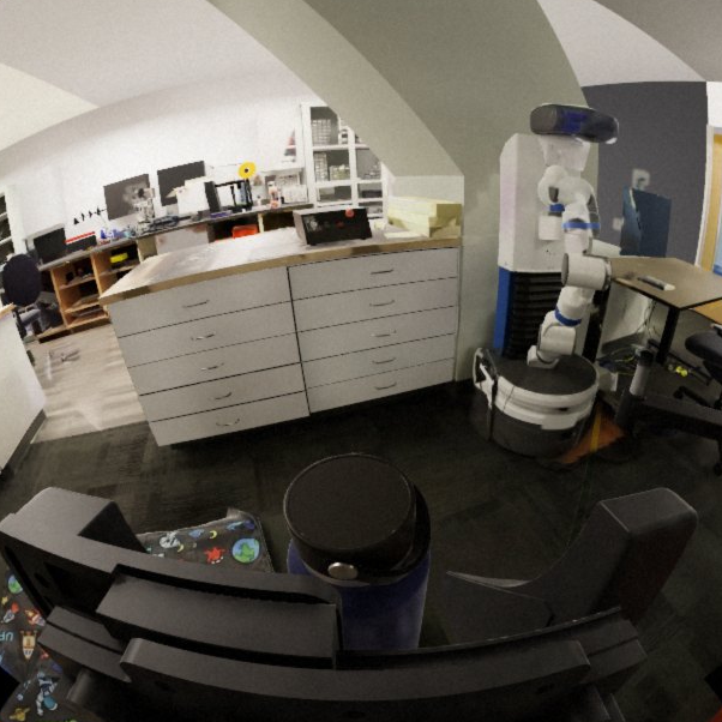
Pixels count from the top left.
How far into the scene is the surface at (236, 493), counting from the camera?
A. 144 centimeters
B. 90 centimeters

A

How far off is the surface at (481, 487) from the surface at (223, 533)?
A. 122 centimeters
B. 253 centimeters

A

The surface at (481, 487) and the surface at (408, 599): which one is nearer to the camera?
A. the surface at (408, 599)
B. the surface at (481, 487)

A

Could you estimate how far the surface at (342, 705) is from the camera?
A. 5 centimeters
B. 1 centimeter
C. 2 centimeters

C

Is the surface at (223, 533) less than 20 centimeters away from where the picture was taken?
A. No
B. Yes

A

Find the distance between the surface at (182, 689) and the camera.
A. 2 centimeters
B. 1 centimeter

A

